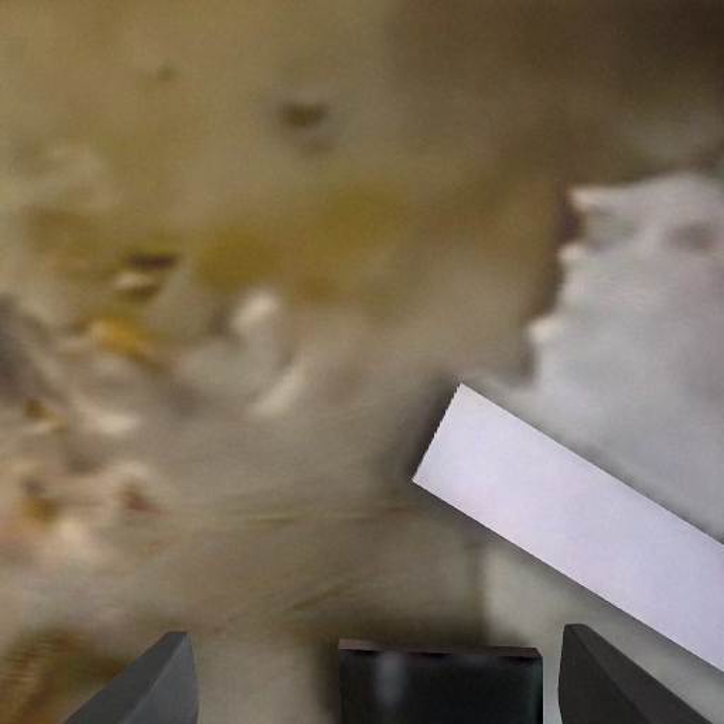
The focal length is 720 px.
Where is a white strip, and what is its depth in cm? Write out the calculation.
Position in the image: (566, 511)
Endpoints: (562, 574), (620, 481)
Apparent size = √((620 - 562)² + (574 - 481)²) = 110 px
True size ≈ 1.8 cm
Depth = focal length × true size / apparent size = 720 × 1.8 / 110 = 11.8 cm
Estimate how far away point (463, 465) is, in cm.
11.9
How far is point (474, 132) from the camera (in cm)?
12.7
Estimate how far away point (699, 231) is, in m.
0.125
